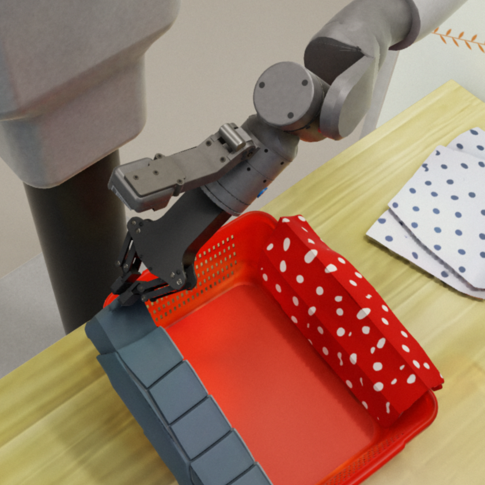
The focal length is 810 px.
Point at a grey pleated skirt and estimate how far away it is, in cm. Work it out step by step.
Location: (127, 340)
Edges: (149, 441), (213, 397)
Size in pixels = √((213 - 149)² + (441 - 397)²) = 78 px
True size ≈ 8.4 cm
Depth = focal length × true size / size in pixels = 810 × 8.4 / 78 = 87.2 cm
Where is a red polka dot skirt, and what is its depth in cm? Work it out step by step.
Location: (334, 324)
Edges: (272, 232), (414, 401)
Size in pixels = √((414 - 272)² + (401 - 232)²) = 221 px
True size ≈ 26.8 cm
Depth = focal length × true size / size in pixels = 810 × 26.8 / 221 = 98.2 cm
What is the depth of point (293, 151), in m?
0.74
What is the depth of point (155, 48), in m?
2.38
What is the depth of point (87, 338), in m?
1.07
